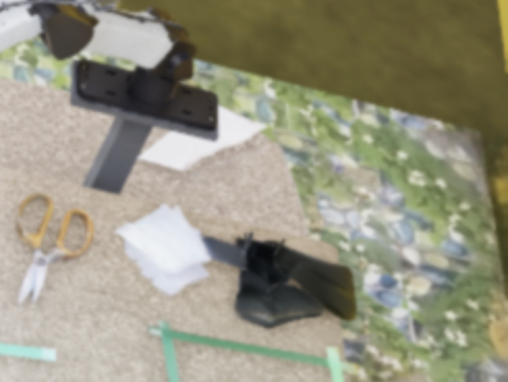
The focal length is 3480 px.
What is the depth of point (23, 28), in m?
4.39
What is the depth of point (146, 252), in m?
4.67
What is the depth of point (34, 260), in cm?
460.0
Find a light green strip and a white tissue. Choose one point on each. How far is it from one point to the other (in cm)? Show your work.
Light green strip: at (52, 356), depth ≈ 448.2 cm
White tissue: at (173, 268), depth ≈ 465.3 cm
Difference across the image ≈ 19.7 cm
Depth difference = 465.3 − 448.2 = 17.1 cm
Straight-line distance = √(difference across the image² + depth difference²) = √(19.7² + 17.1²) = 26.1 cm
